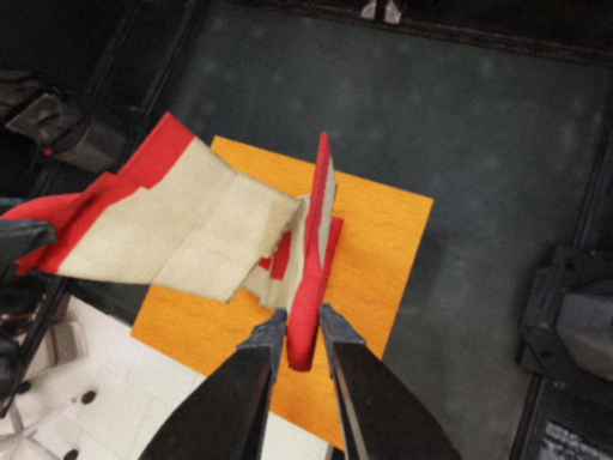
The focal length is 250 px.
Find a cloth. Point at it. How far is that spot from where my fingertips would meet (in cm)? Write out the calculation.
Where the fingertips would meet: at (304, 307), depth ≈ 11.9 cm
Cloth: at (216, 234), depth ≈ 23.8 cm
Forward = object depth - fingertip depth = 23.8 - 11.9 = 11.9 cm
Right of the fingertips ≈ -8.5 cm
Down from the fingertips ≈ -3.3 cm
Distance = √(forward² + right² + down²) = √(11.9² + (-8.5)² + (-3.3)²) = 15.0 cm
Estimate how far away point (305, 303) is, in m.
0.109
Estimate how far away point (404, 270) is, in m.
0.339
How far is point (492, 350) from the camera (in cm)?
38.6
